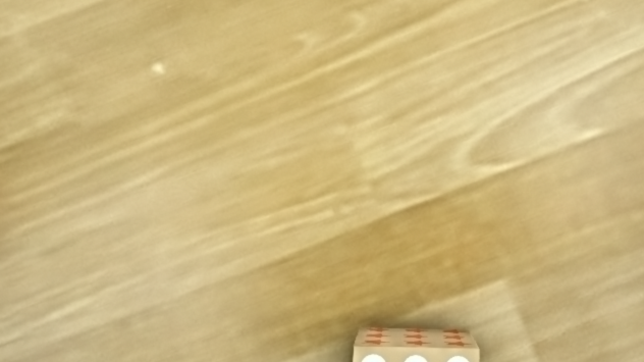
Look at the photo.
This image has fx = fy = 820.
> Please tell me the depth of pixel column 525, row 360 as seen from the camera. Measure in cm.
About 21.3 centimetres.
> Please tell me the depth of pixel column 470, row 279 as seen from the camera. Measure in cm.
About 21.5 centimetres.
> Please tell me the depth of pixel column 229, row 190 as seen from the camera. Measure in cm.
About 22.2 centimetres.
